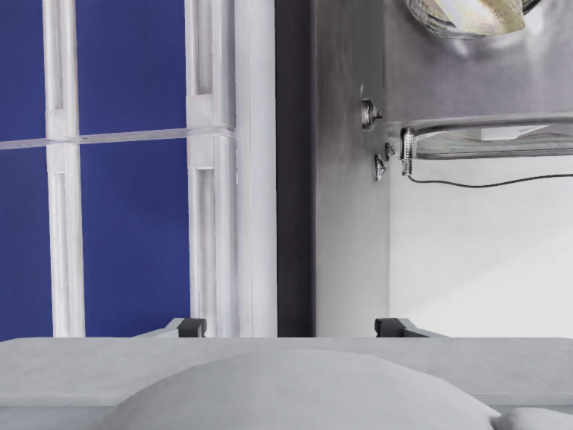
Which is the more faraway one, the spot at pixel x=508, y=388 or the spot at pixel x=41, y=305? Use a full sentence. For the spot at pixel x=508, y=388 versus the spot at pixel x=41, y=305, the deeper object is the spot at pixel x=41, y=305.
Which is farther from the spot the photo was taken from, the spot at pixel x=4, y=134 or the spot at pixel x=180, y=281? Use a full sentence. Comparing the spot at pixel x=180, y=281 and the spot at pixel x=4, y=134, the more distant object is the spot at pixel x=4, y=134.
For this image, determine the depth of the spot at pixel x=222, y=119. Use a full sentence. The depth at the spot at pixel x=222, y=119 is 27.5 centimetres.
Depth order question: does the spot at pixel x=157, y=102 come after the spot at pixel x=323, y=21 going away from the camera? Yes.
